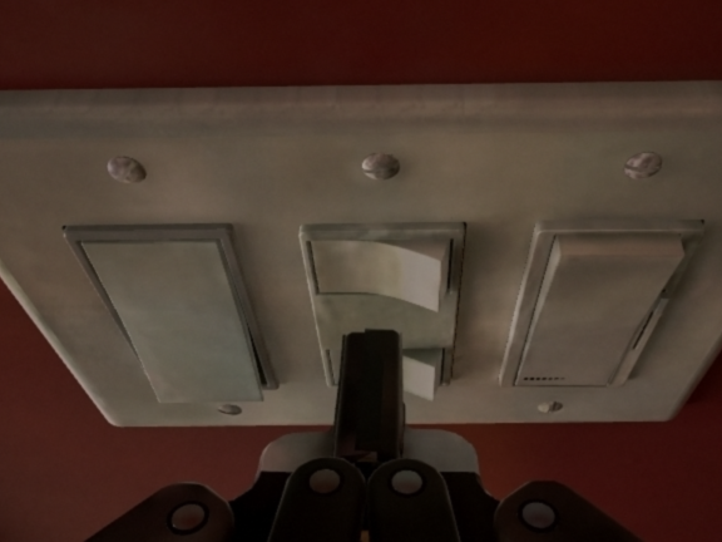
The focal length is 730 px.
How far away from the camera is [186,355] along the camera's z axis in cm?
17.6

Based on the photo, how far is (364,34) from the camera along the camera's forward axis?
0.117m

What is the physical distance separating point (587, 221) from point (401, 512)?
0.231 ft

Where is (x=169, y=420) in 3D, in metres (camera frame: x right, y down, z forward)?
(-0.056, 0.044, 0.216)

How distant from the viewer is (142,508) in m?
0.103

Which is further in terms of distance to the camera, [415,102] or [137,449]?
[137,449]

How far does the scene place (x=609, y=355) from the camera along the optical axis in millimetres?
175

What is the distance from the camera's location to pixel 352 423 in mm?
120

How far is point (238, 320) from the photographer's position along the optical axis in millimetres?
166

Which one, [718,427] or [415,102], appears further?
[718,427]

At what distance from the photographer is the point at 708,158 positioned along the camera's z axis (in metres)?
0.127

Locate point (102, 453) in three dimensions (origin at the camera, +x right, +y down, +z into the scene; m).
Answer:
(-0.089, 0.063, 0.255)

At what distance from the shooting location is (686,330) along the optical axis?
172 millimetres

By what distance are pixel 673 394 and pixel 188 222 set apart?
138mm

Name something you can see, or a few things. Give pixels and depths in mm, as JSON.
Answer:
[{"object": "rocker switch", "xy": [172, 302], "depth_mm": 161}]

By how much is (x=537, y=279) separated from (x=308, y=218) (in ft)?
0.163

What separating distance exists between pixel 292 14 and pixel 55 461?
20.5cm

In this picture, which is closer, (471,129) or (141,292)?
(471,129)
